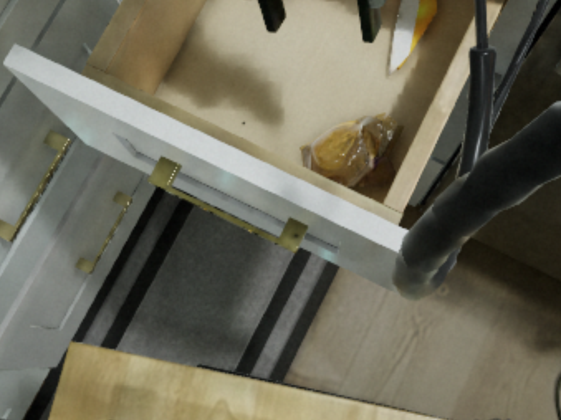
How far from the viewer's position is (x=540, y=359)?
49.19 inches

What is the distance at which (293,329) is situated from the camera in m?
1.285

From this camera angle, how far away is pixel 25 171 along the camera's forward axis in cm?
82.3

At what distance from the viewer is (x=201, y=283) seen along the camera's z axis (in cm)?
132.0

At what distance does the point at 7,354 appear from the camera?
3.203ft

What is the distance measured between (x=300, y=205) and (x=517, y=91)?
347 millimetres

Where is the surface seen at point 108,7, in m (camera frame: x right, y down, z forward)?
(-0.210, -0.248, 0.828)

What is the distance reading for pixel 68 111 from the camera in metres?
0.569

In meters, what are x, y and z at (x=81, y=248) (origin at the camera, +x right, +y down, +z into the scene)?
(-0.329, 0.070, 1.079)

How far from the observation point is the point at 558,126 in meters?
0.101

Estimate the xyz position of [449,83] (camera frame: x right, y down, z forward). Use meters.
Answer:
(0.143, -0.104, 0.525)

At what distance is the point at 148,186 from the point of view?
3.992ft

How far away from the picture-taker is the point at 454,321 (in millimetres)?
1279
